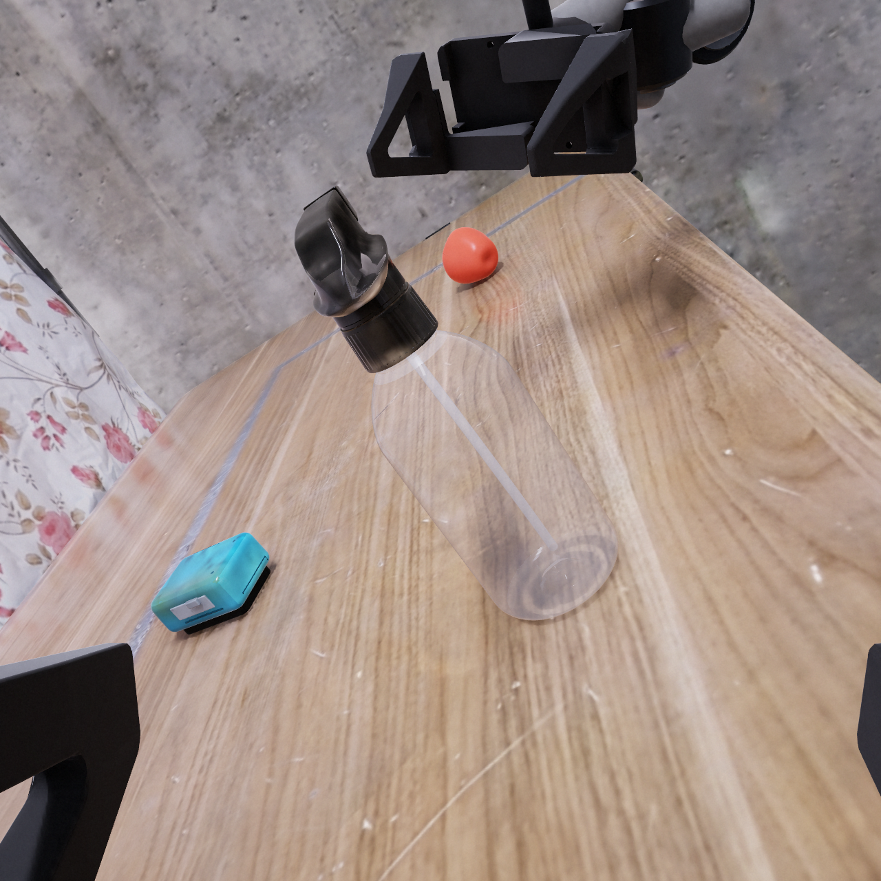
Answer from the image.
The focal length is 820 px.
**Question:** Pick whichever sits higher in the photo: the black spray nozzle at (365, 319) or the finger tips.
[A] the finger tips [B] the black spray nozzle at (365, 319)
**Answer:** B

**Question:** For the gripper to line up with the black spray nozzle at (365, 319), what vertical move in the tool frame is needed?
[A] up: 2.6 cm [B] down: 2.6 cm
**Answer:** A

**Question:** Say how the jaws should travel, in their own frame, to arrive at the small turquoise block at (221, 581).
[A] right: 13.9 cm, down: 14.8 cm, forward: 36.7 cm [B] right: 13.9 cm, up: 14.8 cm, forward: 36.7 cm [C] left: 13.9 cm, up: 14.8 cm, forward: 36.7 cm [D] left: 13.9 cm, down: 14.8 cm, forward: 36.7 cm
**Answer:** D

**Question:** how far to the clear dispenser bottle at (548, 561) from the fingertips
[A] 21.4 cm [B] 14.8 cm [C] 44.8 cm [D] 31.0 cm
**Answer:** A

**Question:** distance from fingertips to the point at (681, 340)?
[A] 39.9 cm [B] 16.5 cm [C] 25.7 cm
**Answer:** A

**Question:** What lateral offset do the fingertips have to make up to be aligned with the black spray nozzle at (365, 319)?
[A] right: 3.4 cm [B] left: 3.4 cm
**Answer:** B

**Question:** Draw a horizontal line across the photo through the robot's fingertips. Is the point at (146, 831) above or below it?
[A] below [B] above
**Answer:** A

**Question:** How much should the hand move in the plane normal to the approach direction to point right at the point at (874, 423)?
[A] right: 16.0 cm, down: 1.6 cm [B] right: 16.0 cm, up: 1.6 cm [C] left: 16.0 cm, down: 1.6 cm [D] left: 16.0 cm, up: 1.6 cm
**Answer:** A

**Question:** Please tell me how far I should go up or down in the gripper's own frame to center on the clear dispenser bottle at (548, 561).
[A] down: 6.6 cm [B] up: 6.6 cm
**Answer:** A

